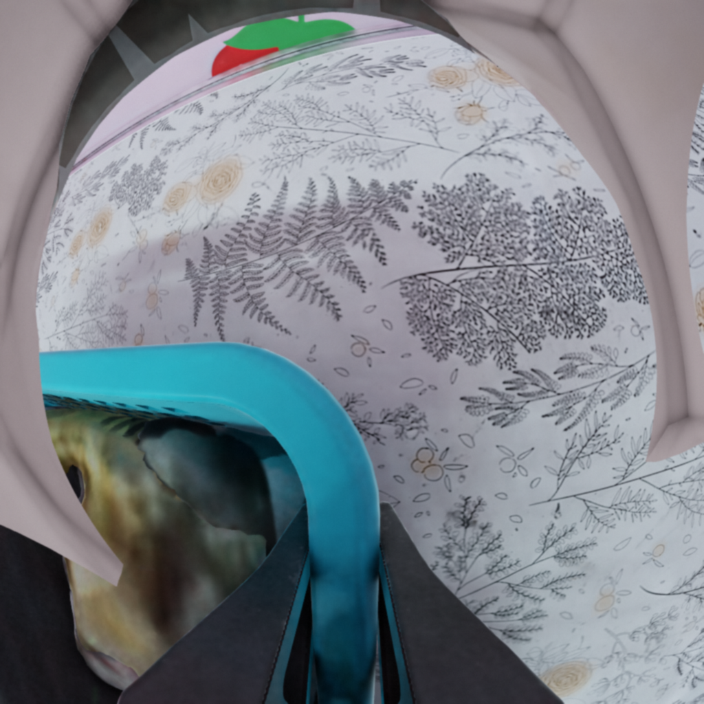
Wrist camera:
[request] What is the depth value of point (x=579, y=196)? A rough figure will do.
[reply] Roughly 15 cm.
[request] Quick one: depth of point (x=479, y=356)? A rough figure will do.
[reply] Roughly 16 cm.
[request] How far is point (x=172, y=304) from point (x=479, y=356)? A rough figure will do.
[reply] Roughly 19 cm.
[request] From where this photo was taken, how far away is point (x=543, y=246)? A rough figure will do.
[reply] Roughly 16 cm.
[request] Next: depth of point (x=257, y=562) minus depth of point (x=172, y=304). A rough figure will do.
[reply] Roughly -12 cm.
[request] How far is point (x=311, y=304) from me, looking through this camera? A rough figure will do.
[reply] Roughly 19 cm.
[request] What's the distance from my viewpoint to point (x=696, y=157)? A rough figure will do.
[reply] Roughly 13 cm.
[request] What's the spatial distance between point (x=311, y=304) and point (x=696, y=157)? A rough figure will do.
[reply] Roughly 28 cm.
